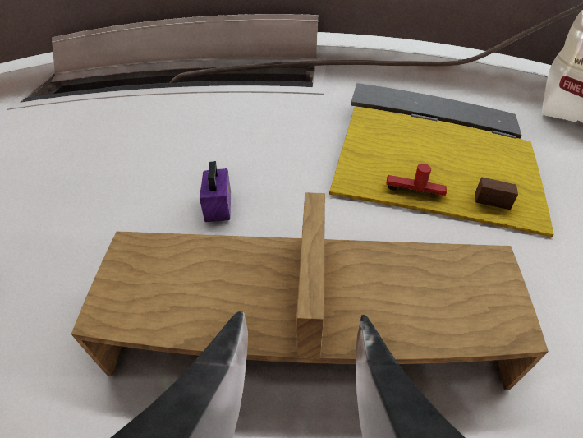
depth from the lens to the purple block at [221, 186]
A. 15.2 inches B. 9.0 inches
B

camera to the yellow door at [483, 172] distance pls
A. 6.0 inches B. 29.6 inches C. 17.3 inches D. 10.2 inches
D

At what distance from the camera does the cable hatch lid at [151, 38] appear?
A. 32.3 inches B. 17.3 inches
B

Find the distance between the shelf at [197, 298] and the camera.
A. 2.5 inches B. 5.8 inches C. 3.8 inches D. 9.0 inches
B

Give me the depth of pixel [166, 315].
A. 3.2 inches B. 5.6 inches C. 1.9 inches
B

